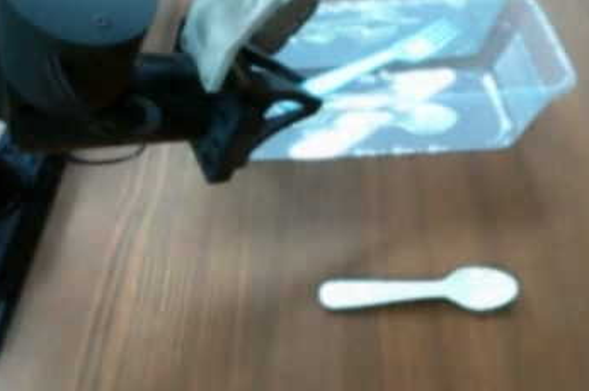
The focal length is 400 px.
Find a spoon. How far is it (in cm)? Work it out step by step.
Pixel: (487, 281)
Opposite edges: (322, 289), (515, 289)
Span in the image = 515 - 322 = 193 px
True span ≈ 15.8 cm
Distance = focal length * true span / span in the image = 400 * 15.8 / 193 = 32.7 cm
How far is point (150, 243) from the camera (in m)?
0.42
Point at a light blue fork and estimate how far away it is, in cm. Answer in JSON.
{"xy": [327, 80], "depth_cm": 31.3}
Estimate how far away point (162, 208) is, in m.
0.44
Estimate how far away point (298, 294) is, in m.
0.37
